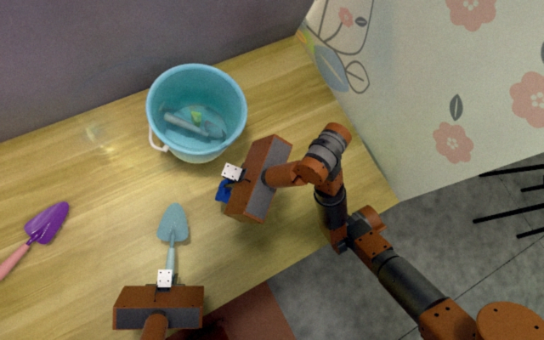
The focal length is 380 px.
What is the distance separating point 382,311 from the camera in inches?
68.53

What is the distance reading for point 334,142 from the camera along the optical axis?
1.878 ft

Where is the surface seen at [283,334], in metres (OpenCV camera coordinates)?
(0.041, 0.594, 1.390)

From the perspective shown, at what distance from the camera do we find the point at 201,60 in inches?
39.84

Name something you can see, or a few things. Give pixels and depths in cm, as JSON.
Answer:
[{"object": "purple trowel", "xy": [49, 226], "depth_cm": 88.2}, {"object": "light blue hand trowel", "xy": [178, 221], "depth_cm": 90.0}, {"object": "stool", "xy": [484, 218], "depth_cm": 187.2}]

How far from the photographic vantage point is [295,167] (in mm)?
587

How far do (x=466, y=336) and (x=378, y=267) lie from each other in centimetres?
18.5

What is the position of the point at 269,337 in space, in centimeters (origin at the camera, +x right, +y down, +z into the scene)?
(-1.1, 60.1, 137.8)

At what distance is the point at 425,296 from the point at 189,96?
2.298ft

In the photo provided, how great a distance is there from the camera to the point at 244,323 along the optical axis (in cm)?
137.3

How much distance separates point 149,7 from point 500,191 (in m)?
1.974

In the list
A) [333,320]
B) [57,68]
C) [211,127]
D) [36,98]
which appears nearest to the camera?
[57,68]

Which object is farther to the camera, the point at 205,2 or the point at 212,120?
the point at 212,120

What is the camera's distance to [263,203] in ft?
2.200

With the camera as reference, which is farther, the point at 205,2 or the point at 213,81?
the point at 213,81

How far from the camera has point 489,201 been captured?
1992 millimetres

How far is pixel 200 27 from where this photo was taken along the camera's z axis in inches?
34.24

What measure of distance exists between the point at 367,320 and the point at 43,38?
1.609 meters
